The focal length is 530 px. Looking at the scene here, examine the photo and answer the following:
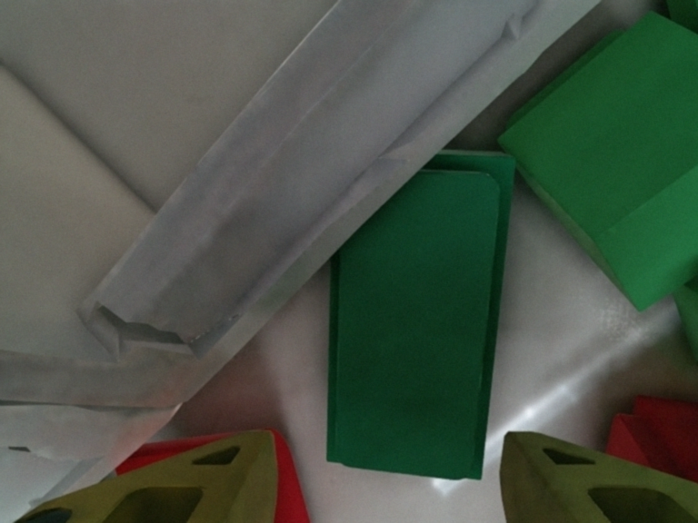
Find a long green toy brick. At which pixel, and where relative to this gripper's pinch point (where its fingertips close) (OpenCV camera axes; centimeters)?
[444,298], offset (1.0, -2.8, -0.5)

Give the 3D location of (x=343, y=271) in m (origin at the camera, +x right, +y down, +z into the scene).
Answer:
(-0.001, 0.002, 0.095)

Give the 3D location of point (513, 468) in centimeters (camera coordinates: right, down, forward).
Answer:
(2.7, 3.4, 8.7)

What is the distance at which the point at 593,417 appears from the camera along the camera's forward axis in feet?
0.392

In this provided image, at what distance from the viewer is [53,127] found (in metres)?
0.114

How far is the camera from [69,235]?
0.307 feet

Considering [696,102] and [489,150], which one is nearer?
[696,102]

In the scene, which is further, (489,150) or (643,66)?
(489,150)

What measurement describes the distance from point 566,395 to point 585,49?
0.073 metres

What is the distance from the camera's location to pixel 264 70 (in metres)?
0.109

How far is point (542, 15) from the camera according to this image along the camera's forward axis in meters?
0.070

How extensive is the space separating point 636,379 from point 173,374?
9.6cm

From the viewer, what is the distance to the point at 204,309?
8.6 centimetres

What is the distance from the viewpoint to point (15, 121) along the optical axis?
0.106 meters

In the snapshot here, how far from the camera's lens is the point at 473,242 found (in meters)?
0.090

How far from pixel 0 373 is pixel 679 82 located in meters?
0.106
